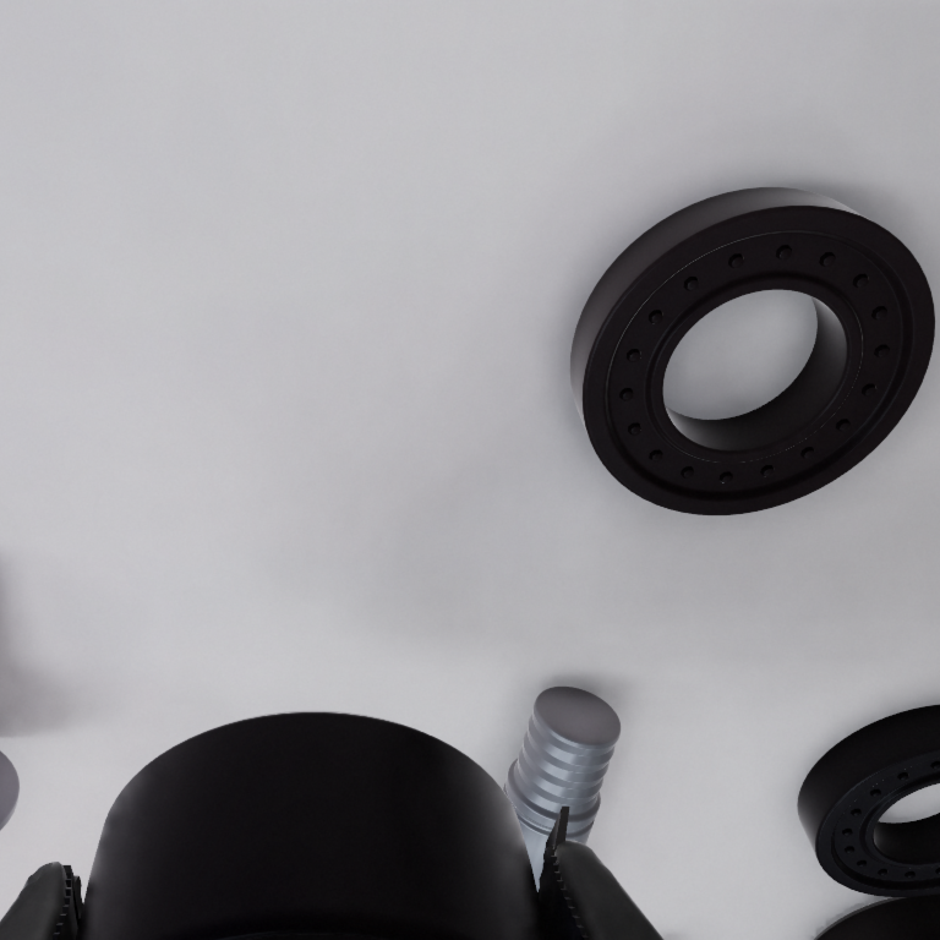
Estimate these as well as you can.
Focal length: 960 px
How close are the fingertips to the black ring seen at x=843, y=853, distance-wise? A rough figure will do. Tell me briefly.
Looks like 12 centimeters.
